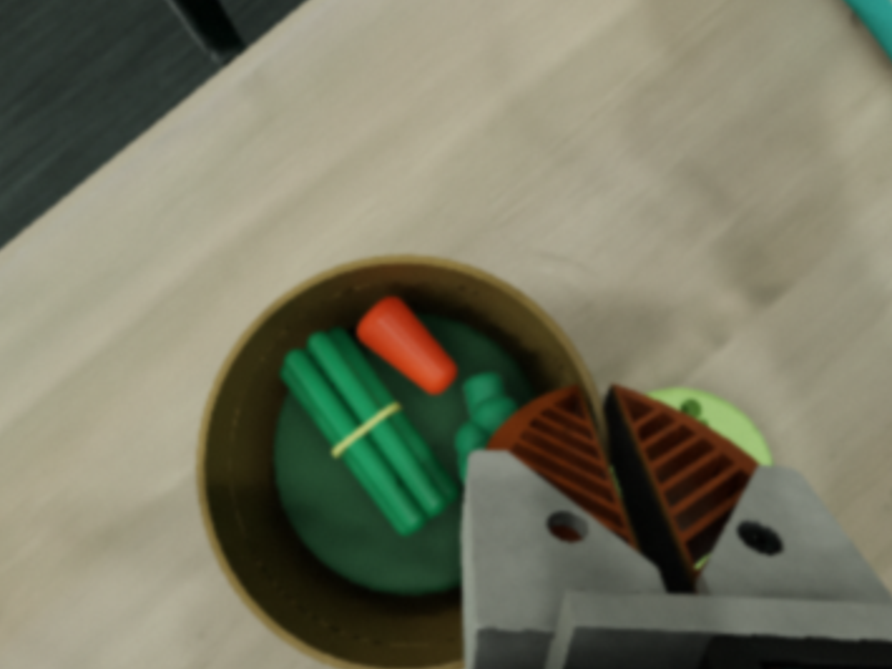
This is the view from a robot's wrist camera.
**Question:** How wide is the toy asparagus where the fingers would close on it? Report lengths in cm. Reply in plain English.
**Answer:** The estimated width of the toy asparagus is 2.9 centimeters.

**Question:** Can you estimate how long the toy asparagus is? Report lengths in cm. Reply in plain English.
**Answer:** Measured end to end, the toy asparagus is approximately 7.6 centimeters.

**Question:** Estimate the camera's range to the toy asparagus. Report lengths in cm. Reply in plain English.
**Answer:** The camera's distance to the toy asparagus comes out to 19.7 centimeters.

